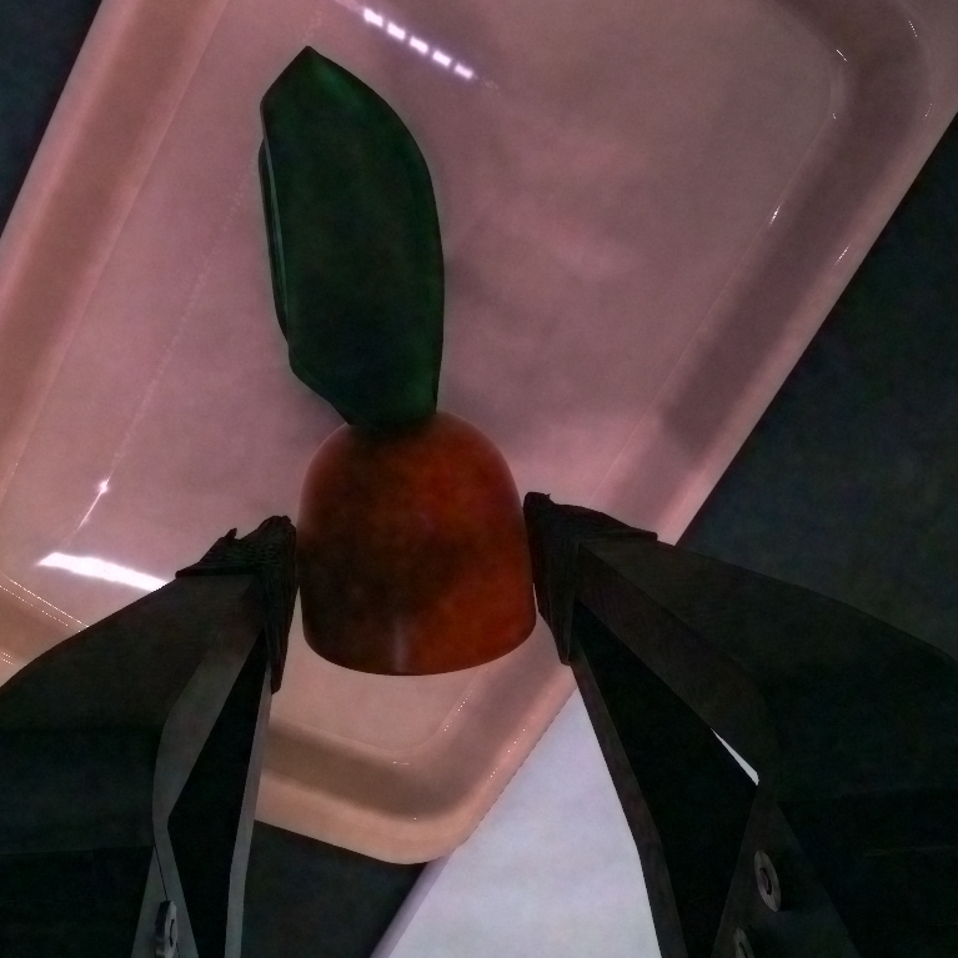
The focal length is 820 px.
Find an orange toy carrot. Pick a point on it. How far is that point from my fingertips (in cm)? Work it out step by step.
Where the fingertips would meet: pixel (406, 522), depth ≈ 15.0 cm
Orange toy carrot: pixel (440, 510), depth ≈ 11.8 cm
Ahead = object depth − fingertip depth = 11.8 − 15.0 = -3.2 cm
Right of the fingertips ≈ 0.4 cm
Down from the fingertips ≈ -0.5 cm
Total distance = √(ahead² + right² + down²) = √((-3.2)² + 0.4² + (-0.5)²) = 3.3 cm
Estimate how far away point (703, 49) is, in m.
0.161
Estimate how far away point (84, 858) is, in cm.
7.2
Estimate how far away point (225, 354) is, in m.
0.172
